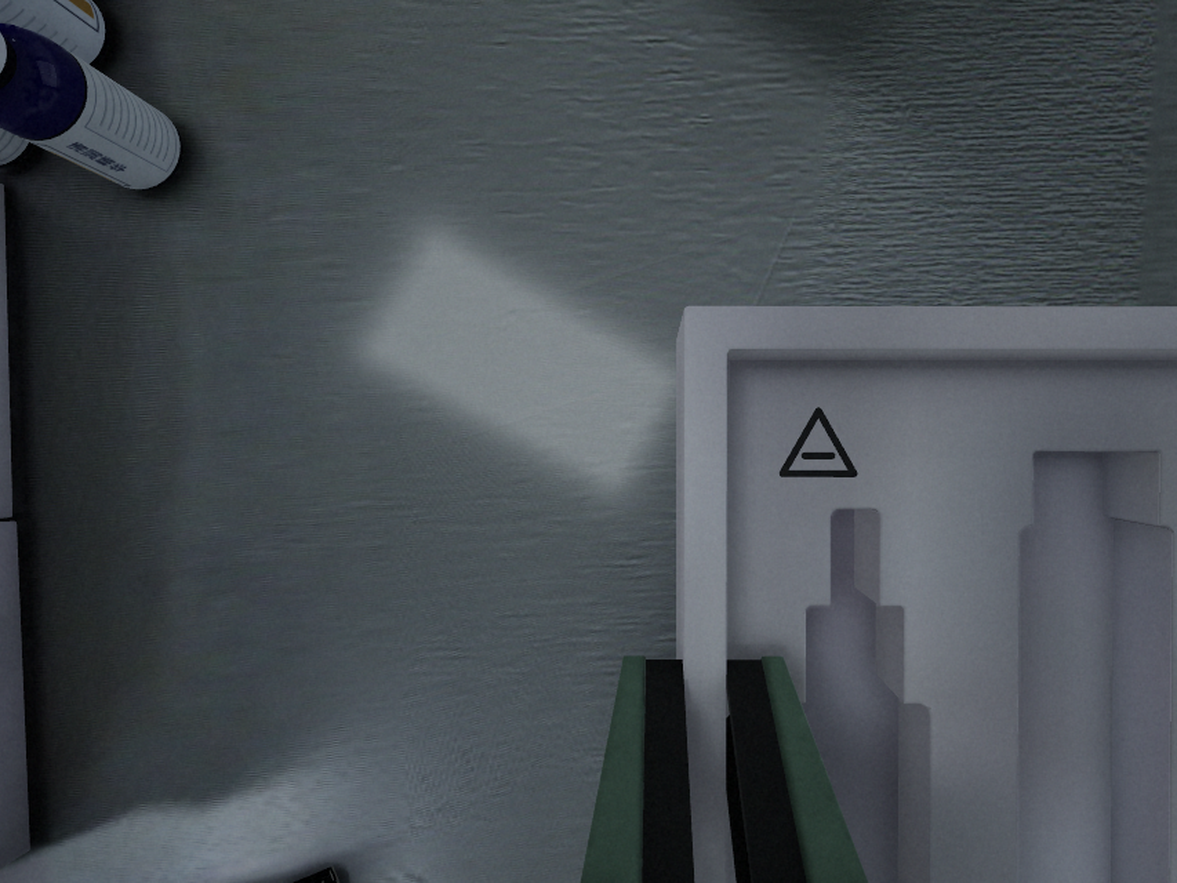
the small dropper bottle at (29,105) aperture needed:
0.032 m
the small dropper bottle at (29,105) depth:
0.203 m
